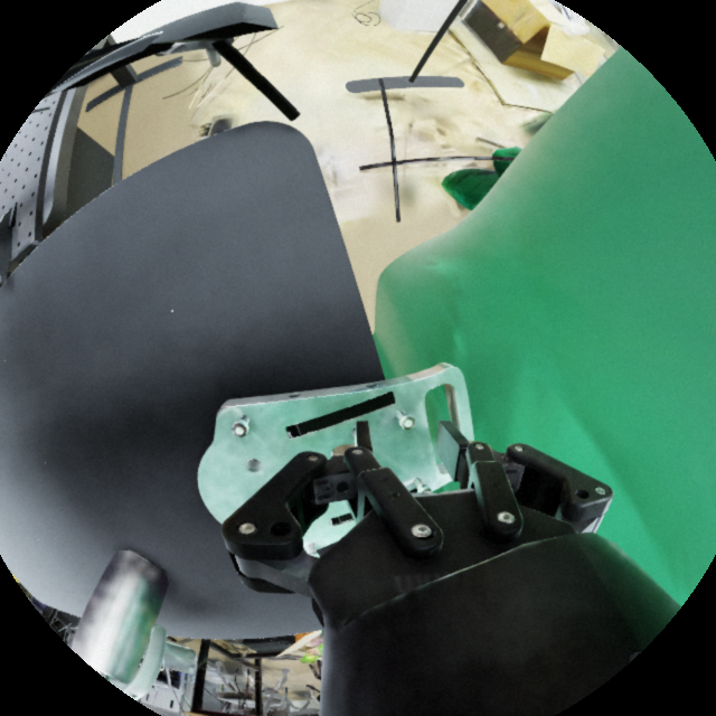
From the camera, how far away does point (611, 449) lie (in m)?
0.155

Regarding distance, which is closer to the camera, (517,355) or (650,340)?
(650,340)

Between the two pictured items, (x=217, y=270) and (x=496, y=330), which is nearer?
(x=217, y=270)

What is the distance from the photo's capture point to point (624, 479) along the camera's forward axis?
0.438 feet

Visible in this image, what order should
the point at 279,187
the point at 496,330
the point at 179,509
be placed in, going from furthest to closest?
the point at 496,330 > the point at 179,509 > the point at 279,187

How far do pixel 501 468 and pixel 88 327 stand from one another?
0.349m

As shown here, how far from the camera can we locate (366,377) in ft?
0.831

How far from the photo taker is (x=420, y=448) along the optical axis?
0.832 feet

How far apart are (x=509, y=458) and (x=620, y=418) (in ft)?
0.499

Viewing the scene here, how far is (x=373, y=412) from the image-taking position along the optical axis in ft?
0.780

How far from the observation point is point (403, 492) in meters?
0.080

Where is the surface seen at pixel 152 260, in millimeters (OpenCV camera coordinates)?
(-186, -89, 197)

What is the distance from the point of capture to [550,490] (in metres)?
0.093

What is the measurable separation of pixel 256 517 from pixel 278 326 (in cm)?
18.1

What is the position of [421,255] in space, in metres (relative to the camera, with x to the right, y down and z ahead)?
(0.183, -0.296, 0.765)

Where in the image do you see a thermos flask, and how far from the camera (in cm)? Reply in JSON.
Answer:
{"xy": [130, 568], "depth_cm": 20.6}

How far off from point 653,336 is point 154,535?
1.845ft

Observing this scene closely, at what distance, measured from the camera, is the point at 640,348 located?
0.488 feet
